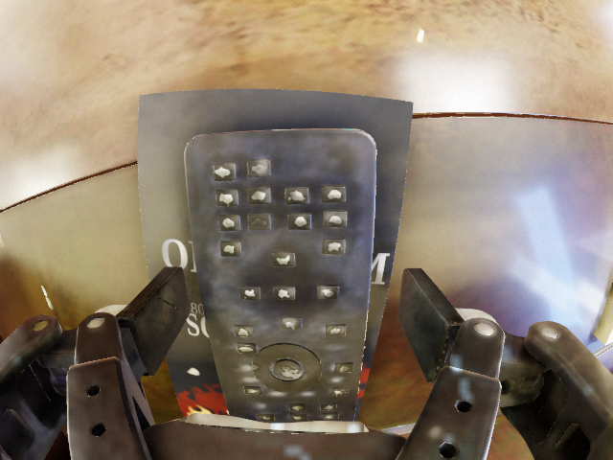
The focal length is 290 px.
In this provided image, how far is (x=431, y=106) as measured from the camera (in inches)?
4.96

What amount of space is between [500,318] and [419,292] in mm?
128

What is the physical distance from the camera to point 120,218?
0.14 m

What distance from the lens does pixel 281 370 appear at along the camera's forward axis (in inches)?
4.02

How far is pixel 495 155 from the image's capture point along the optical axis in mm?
131

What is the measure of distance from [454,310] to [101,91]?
0.20m

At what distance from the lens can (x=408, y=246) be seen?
146mm

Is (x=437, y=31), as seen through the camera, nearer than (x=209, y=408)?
Yes

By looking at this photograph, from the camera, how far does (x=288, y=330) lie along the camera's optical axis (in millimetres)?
98

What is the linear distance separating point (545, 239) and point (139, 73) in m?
0.26

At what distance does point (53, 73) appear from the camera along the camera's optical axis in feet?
0.41

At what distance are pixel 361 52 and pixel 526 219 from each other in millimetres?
133

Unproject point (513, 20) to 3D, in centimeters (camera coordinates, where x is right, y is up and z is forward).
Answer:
(12.7, 12.8, 11.4)

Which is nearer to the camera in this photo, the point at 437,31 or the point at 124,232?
the point at 437,31

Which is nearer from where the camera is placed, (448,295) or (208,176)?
(208,176)

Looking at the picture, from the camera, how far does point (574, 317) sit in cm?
16.3

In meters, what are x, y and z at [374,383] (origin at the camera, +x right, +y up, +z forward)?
(0.045, -0.103, 0.174)

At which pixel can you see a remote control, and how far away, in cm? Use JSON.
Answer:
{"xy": [260, 255], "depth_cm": 9.0}
